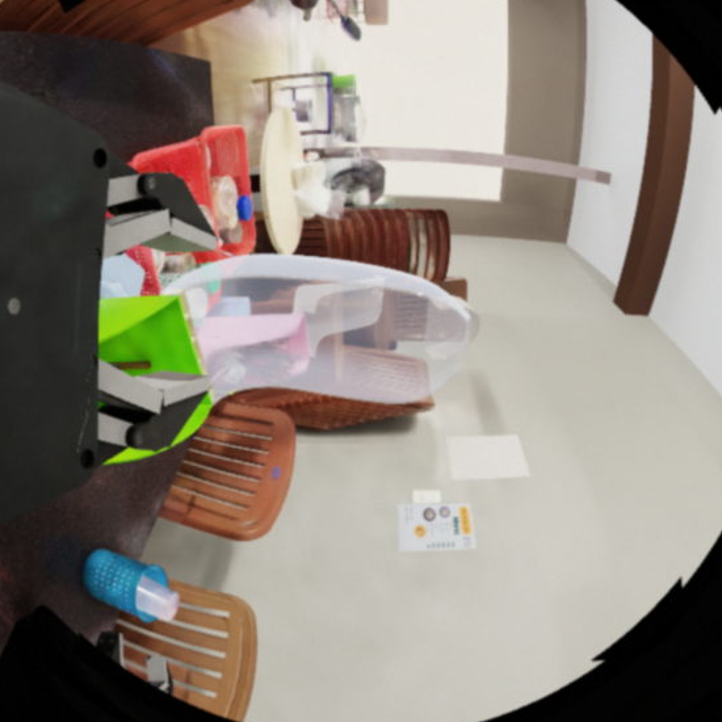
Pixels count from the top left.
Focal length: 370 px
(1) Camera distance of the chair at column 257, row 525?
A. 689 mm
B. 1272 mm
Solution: A.
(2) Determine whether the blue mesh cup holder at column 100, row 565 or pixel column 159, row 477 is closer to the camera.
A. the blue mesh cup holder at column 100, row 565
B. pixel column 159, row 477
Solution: A.
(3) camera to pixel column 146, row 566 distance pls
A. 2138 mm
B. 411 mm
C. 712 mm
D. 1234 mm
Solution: B.
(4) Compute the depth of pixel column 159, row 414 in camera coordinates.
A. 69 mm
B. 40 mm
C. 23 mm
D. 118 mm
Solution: D.
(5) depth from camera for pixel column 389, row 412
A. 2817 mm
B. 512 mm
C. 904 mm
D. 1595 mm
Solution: D.
